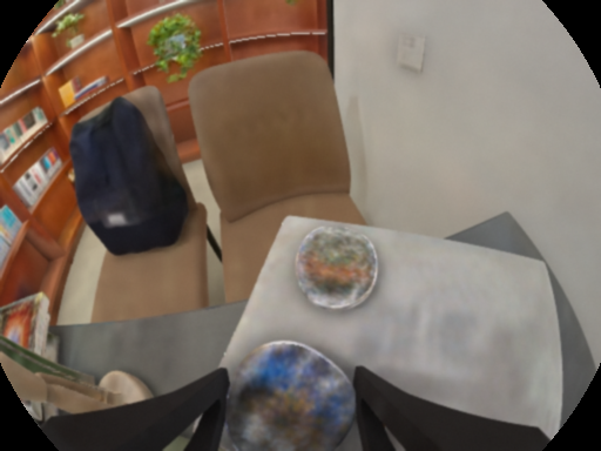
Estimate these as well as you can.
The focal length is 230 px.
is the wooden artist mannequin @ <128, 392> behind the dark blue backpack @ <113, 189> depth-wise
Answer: No.
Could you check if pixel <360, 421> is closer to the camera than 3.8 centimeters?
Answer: No.
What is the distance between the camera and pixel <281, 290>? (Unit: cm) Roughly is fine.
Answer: Approx. 12 centimeters.
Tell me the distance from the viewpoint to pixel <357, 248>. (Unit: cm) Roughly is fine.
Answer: Approx. 13 centimeters.
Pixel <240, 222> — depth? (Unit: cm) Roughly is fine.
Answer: Approx. 68 centimeters.
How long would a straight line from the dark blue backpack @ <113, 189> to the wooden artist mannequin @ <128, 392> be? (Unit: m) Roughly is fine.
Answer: Approx. 0.55 meters.
